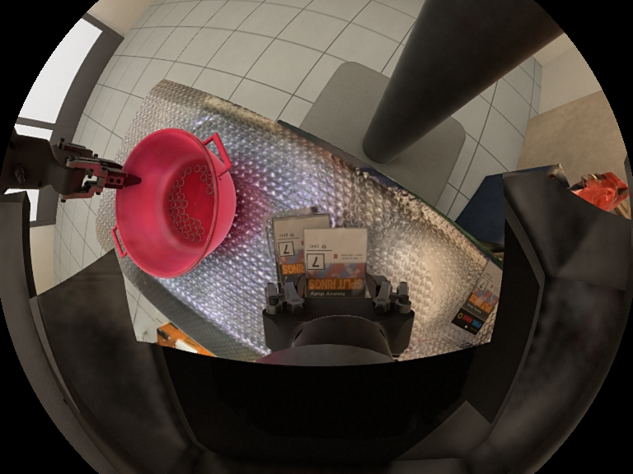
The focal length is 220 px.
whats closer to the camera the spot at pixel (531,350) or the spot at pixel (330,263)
The spot at pixel (531,350).
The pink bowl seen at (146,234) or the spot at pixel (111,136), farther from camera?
The spot at pixel (111,136).
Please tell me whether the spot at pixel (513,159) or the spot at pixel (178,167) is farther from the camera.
The spot at pixel (513,159).
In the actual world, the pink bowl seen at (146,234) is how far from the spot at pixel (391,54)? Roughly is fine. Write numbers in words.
One hundred thirty-one centimetres.
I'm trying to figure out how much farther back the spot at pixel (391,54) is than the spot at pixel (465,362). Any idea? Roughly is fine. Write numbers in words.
Eighty-four centimetres.
